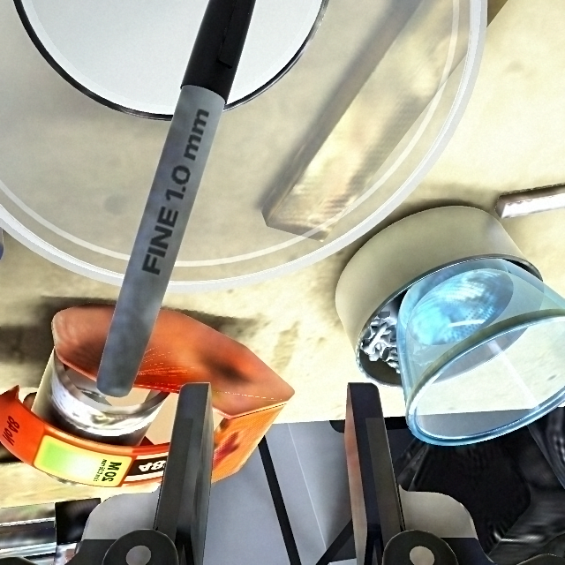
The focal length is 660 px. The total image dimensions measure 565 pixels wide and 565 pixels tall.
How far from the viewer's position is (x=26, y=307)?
0.254 metres

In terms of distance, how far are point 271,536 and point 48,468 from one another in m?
1.717

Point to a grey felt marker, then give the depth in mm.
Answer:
(207, 65), 162 mm

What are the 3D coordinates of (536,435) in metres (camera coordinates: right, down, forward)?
(0.393, 0.237, 1.027)

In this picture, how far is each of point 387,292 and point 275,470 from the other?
5.399 feet

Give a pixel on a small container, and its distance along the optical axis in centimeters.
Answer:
(446,233), 26.2 centimeters

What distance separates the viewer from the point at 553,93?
24.7 cm

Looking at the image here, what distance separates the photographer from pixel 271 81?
0.209 meters

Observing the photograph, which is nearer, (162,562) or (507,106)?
(162,562)

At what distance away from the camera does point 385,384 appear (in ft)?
0.992

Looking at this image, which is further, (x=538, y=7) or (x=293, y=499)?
(x=293, y=499)

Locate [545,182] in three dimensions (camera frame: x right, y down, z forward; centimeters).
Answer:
(11.2, -4.3, 28.2)

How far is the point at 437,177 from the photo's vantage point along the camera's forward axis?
0.263 meters

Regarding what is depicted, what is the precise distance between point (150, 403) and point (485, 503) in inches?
37.59

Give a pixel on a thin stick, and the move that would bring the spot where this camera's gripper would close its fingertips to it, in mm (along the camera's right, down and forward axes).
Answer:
(556,198), offset (117, -65, 132)

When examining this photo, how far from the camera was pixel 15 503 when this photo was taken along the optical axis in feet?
1.901

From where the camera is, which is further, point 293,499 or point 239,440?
point 293,499

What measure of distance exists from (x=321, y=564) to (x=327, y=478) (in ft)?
0.681

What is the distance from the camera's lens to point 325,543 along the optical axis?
61.13 inches

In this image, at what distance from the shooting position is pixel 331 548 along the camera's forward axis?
1517 millimetres
